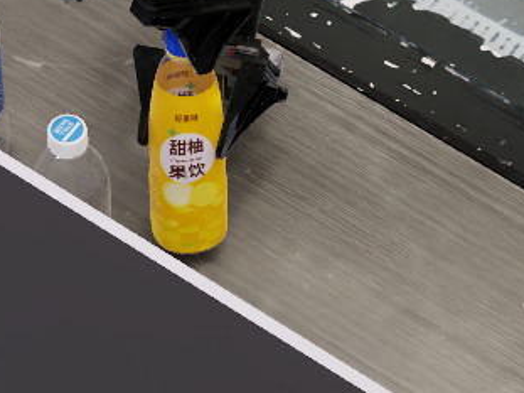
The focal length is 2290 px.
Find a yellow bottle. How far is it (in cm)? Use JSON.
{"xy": [179, 213], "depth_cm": 186.2}
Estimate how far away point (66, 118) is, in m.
1.742
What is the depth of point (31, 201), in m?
0.830
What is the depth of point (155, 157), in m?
1.836
